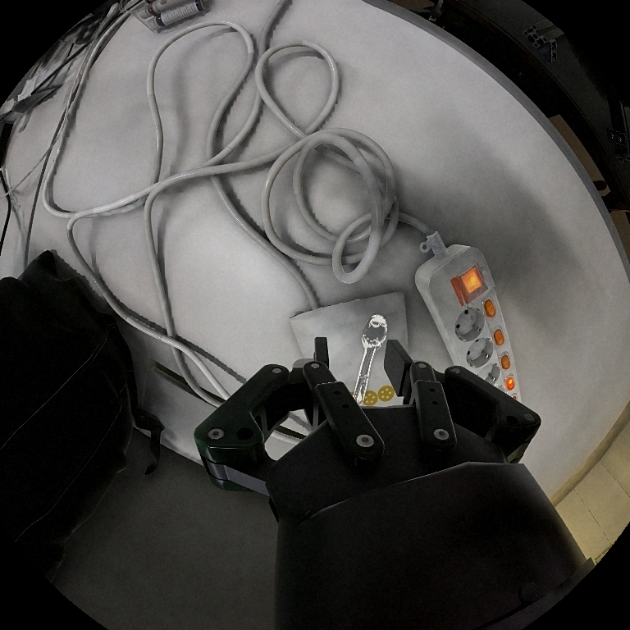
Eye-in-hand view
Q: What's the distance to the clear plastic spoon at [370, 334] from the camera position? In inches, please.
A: The camera is 10.8 in from the clear plastic spoon at [370, 334].
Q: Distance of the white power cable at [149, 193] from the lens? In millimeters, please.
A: It's about 199 mm away.
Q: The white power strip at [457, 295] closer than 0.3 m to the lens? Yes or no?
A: Yes
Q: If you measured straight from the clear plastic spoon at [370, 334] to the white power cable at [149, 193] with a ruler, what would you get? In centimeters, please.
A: Around 27.2 cm, point to point.
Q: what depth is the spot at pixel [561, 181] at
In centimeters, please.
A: Looks like 21.4 cm.
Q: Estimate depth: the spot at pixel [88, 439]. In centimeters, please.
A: Its depth is about 16.3 cm.
